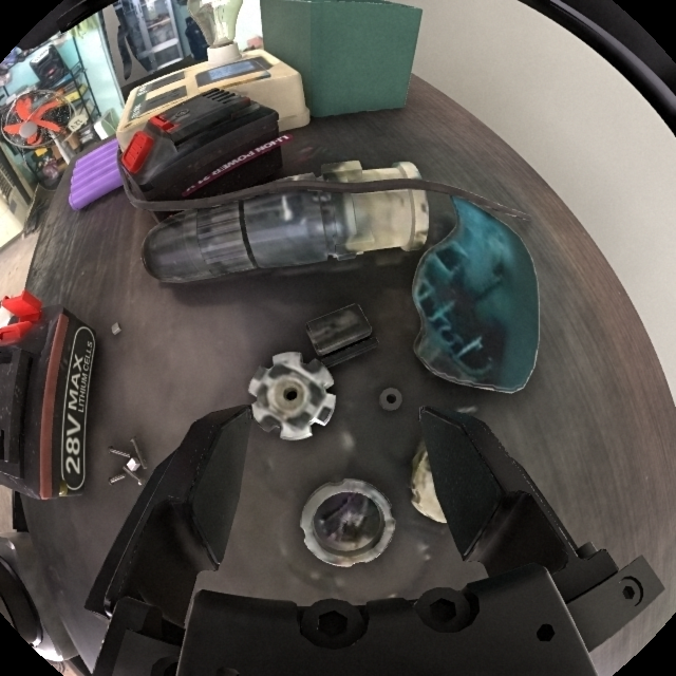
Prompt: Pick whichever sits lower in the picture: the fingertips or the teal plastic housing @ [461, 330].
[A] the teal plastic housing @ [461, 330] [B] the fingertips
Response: [B]

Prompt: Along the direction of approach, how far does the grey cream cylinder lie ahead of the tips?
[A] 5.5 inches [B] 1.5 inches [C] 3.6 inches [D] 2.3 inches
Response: [D]

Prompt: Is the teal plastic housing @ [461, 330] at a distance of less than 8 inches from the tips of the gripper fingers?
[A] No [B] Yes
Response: [B]

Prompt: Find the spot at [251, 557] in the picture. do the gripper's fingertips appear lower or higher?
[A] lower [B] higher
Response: [B]

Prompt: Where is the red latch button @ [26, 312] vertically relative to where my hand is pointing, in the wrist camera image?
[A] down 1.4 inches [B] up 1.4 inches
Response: [B]

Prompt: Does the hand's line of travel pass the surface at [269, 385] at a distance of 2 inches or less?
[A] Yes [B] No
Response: [A]

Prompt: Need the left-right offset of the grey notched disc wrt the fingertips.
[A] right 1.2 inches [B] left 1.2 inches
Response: [B]

